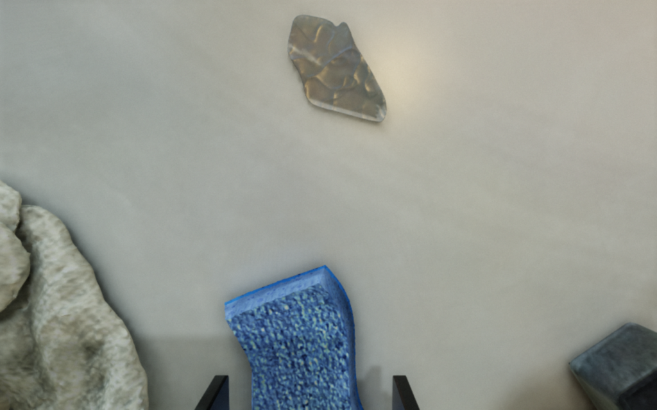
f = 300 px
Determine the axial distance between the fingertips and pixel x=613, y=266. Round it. Approximately 2 centimetres.
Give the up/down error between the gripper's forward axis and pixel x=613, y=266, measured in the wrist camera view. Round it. Up 6 centimetres.
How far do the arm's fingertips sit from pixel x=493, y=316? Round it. Approximately 12 centimetres.
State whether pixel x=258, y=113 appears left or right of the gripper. Left.
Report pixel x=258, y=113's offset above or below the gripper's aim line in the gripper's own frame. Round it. Up 15 centimetres.
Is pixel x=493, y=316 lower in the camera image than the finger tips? No.
